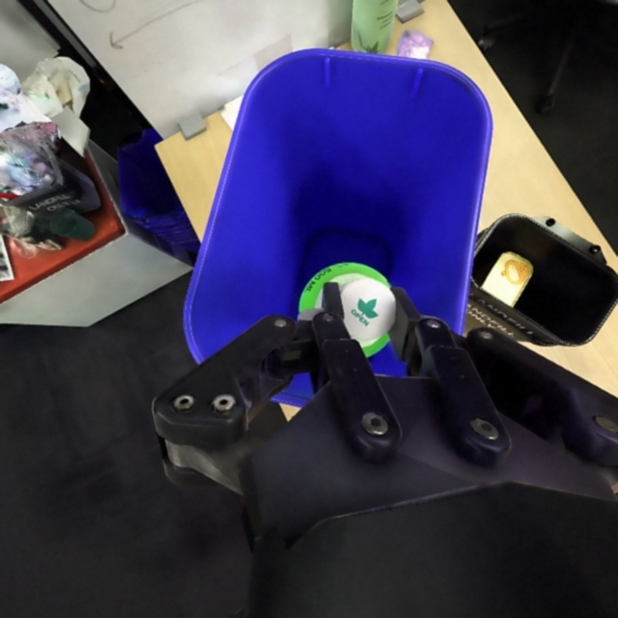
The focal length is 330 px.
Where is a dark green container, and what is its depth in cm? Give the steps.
Position in the image: (62, 222)
Edge pixels: (68, 237), (76, 213)
Size in pixels = sqrt((76 - 68)^2 + (237 - 213)^2) = 25 px
Actual size: about 6.6 cm
Distance from the camera = focal length * actual size / size in pixels = 330 * 6.6 / 25 = 87.1 cm
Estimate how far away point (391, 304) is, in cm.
15.6
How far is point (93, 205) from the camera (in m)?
0.895
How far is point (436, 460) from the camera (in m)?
0.074
